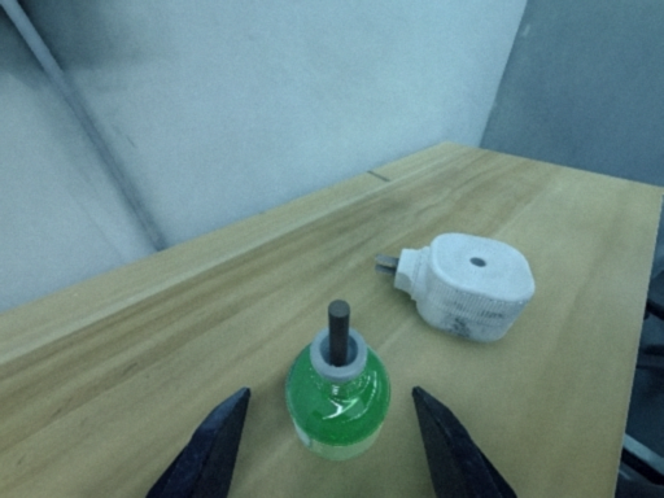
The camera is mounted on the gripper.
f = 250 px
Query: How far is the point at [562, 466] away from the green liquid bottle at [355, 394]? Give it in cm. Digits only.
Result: 9.7
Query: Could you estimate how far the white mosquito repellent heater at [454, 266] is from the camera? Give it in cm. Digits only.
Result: 14.2
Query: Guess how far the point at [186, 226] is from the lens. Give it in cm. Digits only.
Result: 24.3
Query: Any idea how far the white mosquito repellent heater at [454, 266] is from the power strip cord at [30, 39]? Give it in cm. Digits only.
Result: 25.5
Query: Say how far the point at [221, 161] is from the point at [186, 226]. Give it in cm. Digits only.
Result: 7.1
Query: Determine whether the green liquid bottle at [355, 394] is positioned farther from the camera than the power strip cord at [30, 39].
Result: no
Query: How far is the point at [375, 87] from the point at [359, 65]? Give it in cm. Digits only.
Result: 3.9
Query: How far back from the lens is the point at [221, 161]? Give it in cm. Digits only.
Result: 23.7
